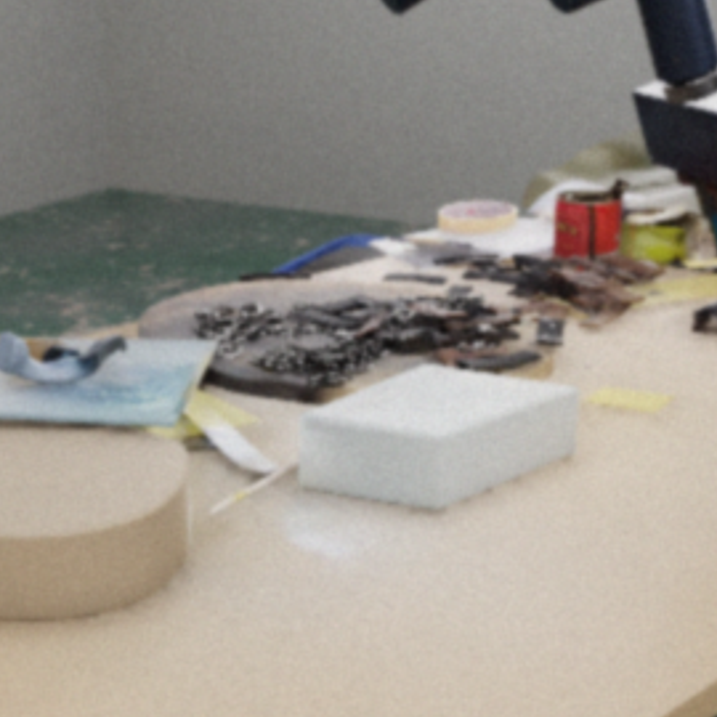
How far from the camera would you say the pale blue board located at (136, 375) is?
~40.9 in
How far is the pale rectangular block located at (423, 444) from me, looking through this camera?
~35.6 in
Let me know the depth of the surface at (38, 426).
~35.7 in
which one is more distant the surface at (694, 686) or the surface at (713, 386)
the surface at (713, 386)
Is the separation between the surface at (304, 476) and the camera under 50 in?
yes
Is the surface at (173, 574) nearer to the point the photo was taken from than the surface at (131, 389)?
yes
